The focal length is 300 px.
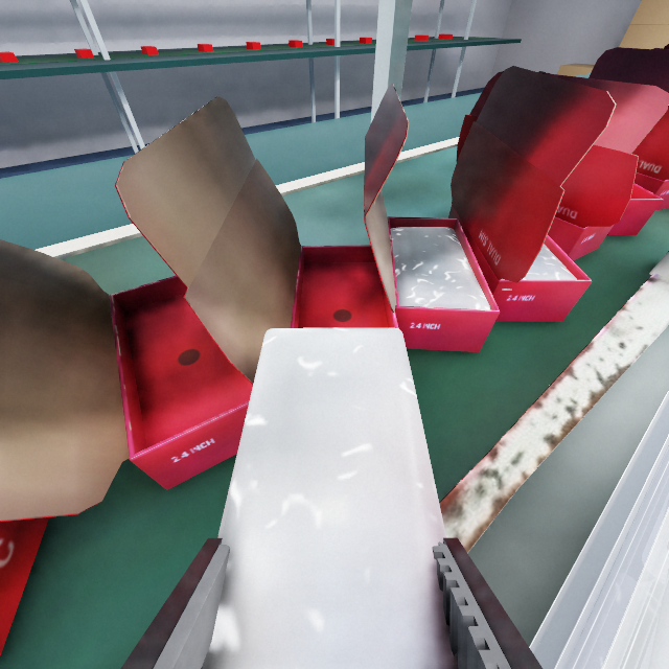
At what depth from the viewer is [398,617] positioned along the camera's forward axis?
0.06 metres

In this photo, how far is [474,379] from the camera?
8.56 inches

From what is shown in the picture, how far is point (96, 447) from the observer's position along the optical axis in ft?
0.42

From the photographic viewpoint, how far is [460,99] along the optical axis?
953 millimetres

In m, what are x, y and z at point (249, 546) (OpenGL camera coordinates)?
(-0.020, -0.051, -0.073)

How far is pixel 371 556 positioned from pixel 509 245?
8.58 inches

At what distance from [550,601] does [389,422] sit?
0.13 m

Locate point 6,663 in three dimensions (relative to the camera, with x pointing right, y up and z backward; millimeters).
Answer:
(-132, -133, -123)

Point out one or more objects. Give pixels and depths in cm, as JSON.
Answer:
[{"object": "clear plastic tray", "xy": [597, 635], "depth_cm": 10.5}, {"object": "red box", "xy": [458, 333], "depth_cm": 22.1}]

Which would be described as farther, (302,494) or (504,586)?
(504,586)

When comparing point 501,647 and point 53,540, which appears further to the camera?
point 53,540

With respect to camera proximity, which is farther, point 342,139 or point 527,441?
point 342,139

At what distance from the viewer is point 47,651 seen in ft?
0.41

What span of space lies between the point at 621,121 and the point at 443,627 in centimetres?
33.4

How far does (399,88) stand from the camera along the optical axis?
1.494ft

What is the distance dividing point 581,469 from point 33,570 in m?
0.29

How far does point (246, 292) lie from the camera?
156 millimetres

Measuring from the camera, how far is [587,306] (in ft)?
0.89
